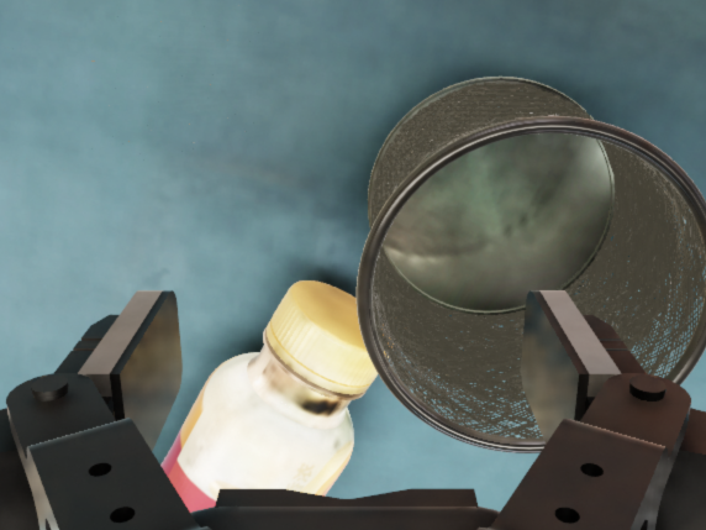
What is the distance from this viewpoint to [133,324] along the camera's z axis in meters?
0.14

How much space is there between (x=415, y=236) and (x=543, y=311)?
0.13 metres

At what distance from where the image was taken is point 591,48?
0.25 meters

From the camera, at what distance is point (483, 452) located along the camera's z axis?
11.98 inches

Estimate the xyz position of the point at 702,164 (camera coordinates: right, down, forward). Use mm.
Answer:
(119, -34, 261)

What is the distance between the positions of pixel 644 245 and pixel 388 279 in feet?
0.26

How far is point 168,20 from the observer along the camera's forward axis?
0.25 m

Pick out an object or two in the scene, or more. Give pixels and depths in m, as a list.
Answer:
- black pen holder [481,216]: 0.266 m

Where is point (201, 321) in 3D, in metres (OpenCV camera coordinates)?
(-0.056, 0.021, 0.287)

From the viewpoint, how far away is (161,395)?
0.14 meters

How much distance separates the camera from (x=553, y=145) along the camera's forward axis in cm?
25.7

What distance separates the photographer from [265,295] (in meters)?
0.28

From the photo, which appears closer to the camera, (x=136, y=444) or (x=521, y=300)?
(x=136, y=444)

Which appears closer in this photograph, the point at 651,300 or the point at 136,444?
the point at 136,444

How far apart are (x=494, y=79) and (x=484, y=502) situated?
16.8 cm

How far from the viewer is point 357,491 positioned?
31.3 cm

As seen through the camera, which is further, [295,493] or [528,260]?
[528,260]

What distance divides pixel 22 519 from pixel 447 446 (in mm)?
213
